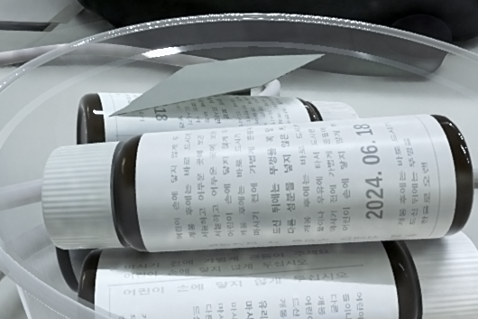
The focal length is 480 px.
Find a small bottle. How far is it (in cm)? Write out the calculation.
Location: (289, 161)
Edges: (112, 197), (473, 173)
Size in the image = sqrt((473 - 112)^2 + (197 - 173)^2) = 362 px
Physical size ≈ 6.3 cm
Depth = focal length * physical size / size in the image = 480 * 6.3 / 362 = 8.4 cm
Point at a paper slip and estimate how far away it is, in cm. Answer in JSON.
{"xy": [256, 70], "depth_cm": 12.7}
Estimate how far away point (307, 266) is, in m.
0.090
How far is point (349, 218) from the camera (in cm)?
8.4
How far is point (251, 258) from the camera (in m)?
0.092
